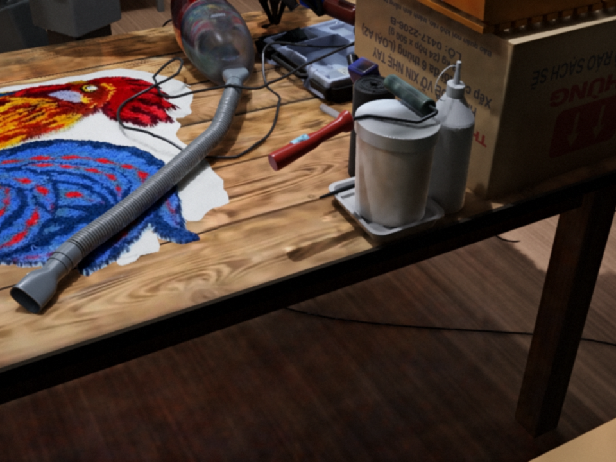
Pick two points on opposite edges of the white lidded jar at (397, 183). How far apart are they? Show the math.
Actual size ~ 10.9 cm
Opposite edges: (355, 178), (428, 187)
Apparent size = sqrt((428 - 355)**2 + (187 - 178)**2) = 74 px
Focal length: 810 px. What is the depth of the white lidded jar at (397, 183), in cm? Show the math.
Depth = focal length * actual size / apparent size = 810 * 10.9 / 74 = 119.3 cm
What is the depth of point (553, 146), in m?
1.326
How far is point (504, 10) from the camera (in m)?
1.160
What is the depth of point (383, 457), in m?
1.781
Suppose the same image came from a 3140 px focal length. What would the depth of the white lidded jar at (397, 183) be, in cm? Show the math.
Depth = focal length * actual size / apparent size = 3140 * 10.9 / 74 = 462.5 cm
